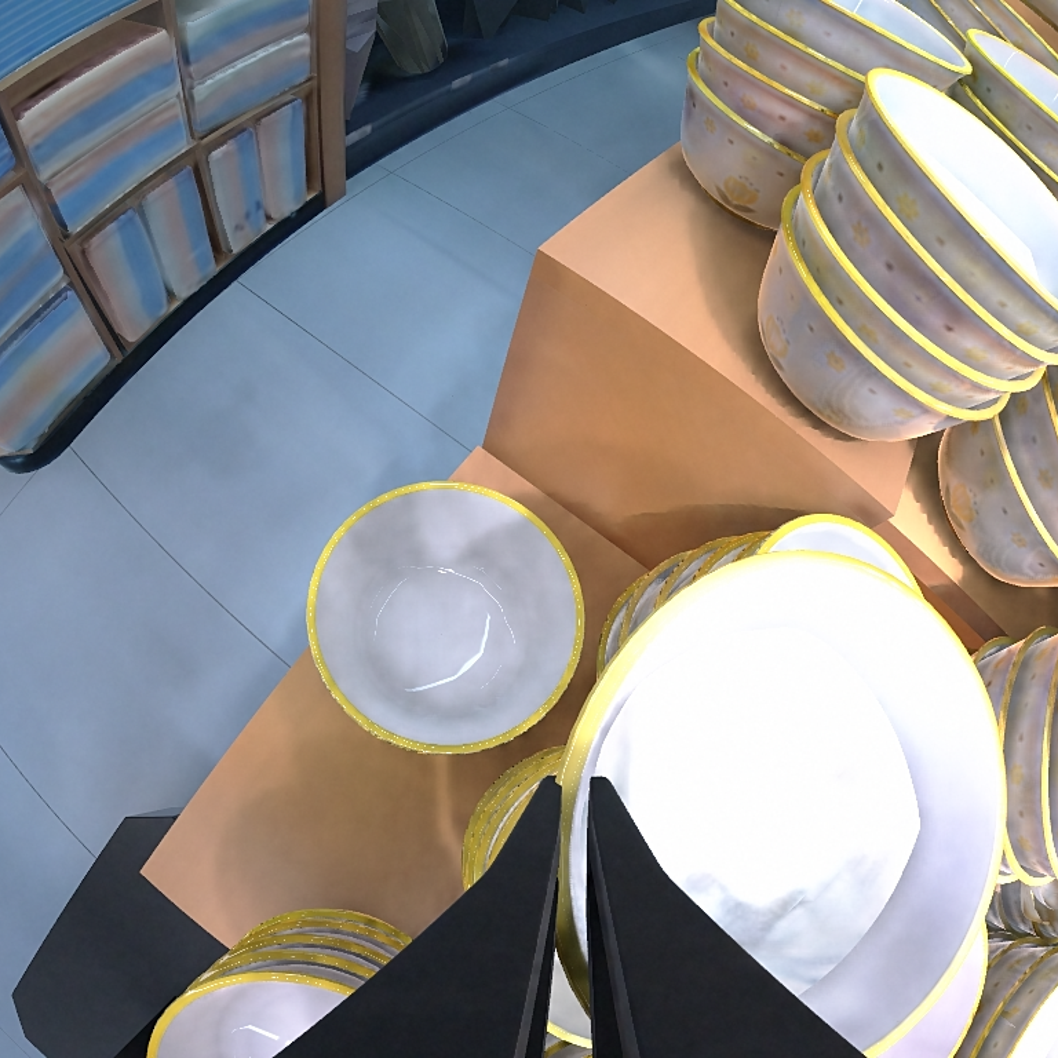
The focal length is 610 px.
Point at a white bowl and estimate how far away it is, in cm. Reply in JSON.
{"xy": [458, 634], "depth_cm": 30.6}
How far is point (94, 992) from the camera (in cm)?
57.8
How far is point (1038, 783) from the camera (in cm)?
16.1
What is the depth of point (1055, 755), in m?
0.160
